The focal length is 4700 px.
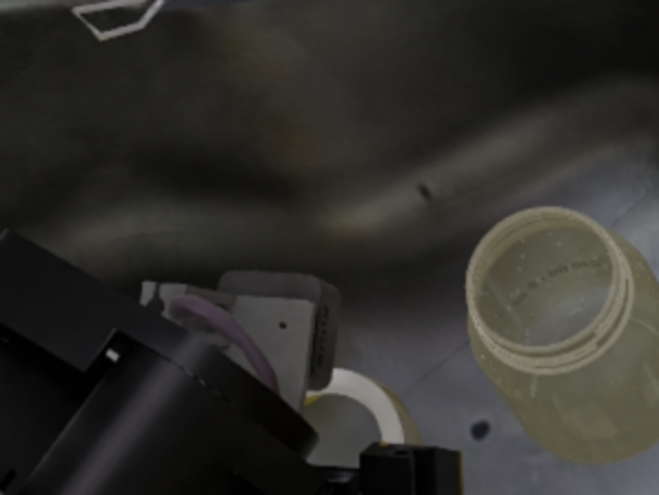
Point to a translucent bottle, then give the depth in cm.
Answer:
(624, 340), 177.4 cm

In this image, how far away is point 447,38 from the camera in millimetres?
1816

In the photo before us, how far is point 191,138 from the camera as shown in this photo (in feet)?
6.100

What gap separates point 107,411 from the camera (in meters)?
1.353

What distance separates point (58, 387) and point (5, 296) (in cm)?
3.8

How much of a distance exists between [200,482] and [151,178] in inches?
22.39

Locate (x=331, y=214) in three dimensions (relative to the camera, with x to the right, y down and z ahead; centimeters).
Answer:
(0.1, -1.3, 190.6)

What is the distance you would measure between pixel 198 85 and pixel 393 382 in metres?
0.161

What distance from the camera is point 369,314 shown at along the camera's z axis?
1904 mm

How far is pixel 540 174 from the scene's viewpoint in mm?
1899

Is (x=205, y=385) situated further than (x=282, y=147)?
No

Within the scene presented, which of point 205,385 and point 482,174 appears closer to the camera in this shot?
point 205,385

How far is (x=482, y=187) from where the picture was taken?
190.0 centimetres

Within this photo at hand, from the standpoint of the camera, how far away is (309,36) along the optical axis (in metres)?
1.783

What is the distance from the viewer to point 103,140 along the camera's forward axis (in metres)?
1.872

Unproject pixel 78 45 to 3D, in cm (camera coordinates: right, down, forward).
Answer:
(-9.6, -7.7, 179.2)

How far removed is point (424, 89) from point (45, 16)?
0.526 ft

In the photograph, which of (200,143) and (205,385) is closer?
(205,385)
